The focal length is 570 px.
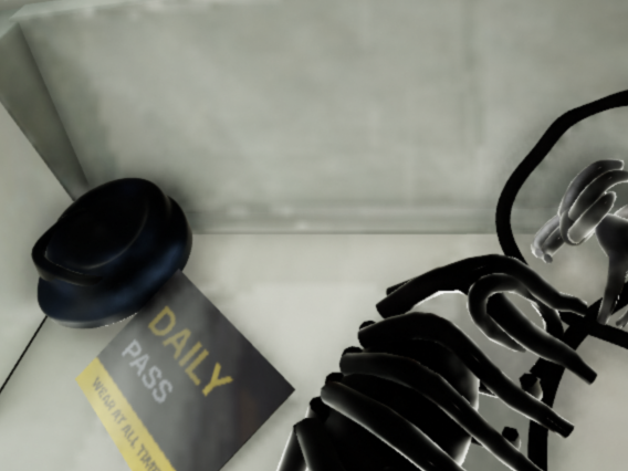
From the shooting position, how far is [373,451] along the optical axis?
0.10m

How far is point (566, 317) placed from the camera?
0.420 ft

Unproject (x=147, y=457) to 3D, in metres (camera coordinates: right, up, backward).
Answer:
(-0.039, -0.052, -0.135)

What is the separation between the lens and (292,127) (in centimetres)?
16.0

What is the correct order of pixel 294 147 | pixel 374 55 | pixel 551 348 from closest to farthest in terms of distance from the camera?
pixel 551 348 → pixel 374 55 → pixel 294 147

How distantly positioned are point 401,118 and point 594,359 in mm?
75

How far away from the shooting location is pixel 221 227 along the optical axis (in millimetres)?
182

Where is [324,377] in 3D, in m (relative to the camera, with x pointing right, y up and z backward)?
(0.003, -0.035, -0.140)

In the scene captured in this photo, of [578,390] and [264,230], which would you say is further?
[264,230]

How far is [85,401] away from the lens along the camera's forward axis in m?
0.15

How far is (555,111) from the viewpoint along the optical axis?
0.14 meters

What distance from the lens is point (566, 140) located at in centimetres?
14.2

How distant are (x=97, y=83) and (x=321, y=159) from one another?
0.07 m

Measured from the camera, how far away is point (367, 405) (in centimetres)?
10.1

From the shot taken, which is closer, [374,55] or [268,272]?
[374,55]

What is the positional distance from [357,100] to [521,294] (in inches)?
2.62

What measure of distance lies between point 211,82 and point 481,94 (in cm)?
7.4

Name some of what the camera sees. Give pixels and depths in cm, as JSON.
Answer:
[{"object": "daily pass card", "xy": [186, 415], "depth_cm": 13.8}]
